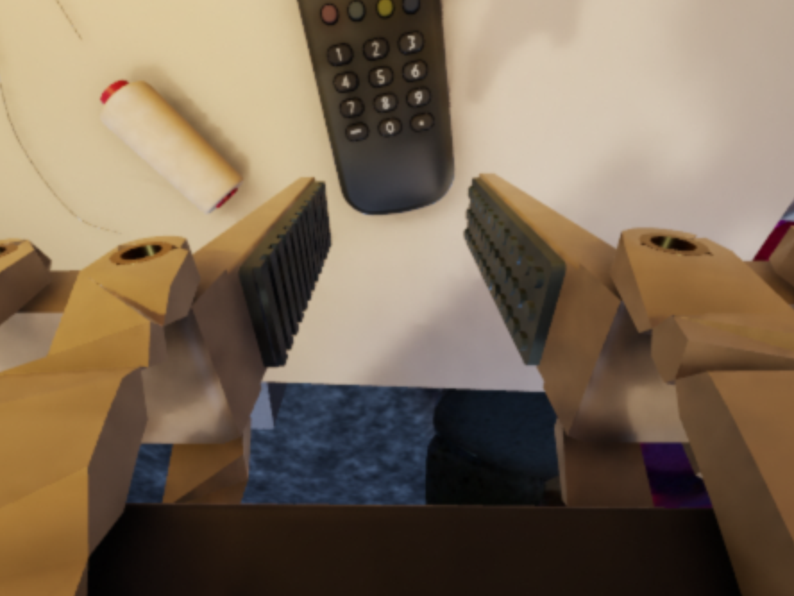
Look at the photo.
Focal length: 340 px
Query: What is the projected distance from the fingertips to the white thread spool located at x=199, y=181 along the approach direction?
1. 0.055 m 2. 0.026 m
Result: 1
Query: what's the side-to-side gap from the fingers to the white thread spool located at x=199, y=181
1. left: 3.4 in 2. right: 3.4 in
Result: 1
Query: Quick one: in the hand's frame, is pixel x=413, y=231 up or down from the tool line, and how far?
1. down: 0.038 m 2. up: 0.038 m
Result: 1
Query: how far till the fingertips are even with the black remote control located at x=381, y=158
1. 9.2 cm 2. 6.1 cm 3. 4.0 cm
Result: 2
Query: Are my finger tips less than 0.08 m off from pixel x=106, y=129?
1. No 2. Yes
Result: 1
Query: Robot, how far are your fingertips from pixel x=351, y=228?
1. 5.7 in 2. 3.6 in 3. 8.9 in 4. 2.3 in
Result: 2
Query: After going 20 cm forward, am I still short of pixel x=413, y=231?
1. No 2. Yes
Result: 1
